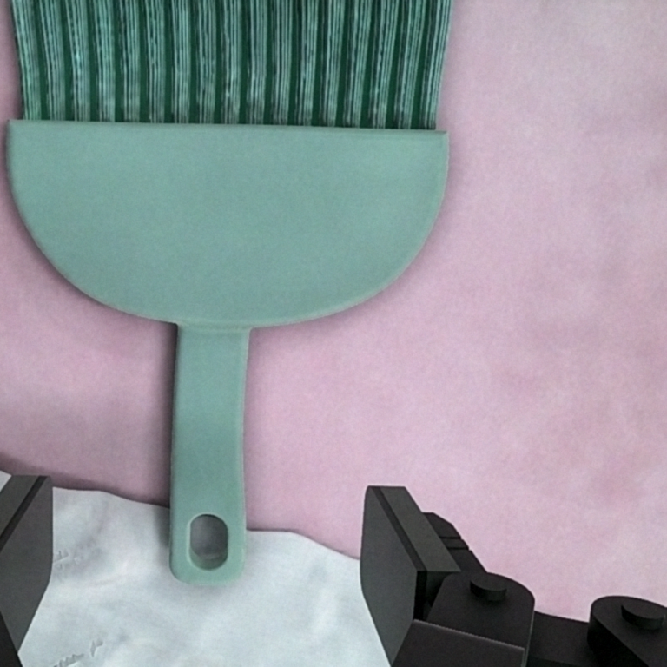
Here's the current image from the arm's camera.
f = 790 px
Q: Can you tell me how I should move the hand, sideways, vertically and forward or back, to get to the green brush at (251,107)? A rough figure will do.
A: 0 inches right / 3 inches up / 3 inches forward
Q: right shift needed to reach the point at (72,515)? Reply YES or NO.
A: NO
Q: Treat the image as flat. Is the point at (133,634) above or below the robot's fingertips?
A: below
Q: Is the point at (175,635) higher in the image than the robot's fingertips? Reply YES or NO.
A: NO
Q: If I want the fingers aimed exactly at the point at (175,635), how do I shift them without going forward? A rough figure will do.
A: 0 inches left / 3 inches down
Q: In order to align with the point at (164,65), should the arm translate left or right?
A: left
